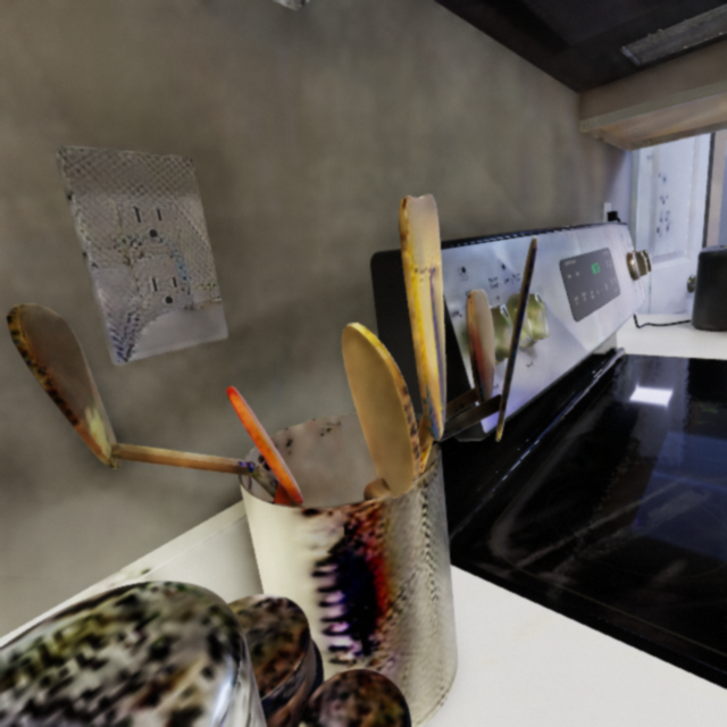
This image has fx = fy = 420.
**Question:** The wooden utensil at (386, 431) and the upright wooden spatula at (429, 301): which of them is farther from the lens?
**Answer:** upright wooden spatula

**Question:** depth from camera for the point at (677, 251)
(Unit: centimetres) Leave out the unit.
**Answer:** 147.4

**Question:** Looking at this photo, what's the depth of the red utensil at (266, 448)? (Unit: centimetres) Leave out the unit.
**Answer:** 19.5

**Question:** Tell me by how much the point at (320, 169) is farther from the camera than the point at (216, 26). (Unit: centimetres) Leave out the unit.
**Answer:** 7.7

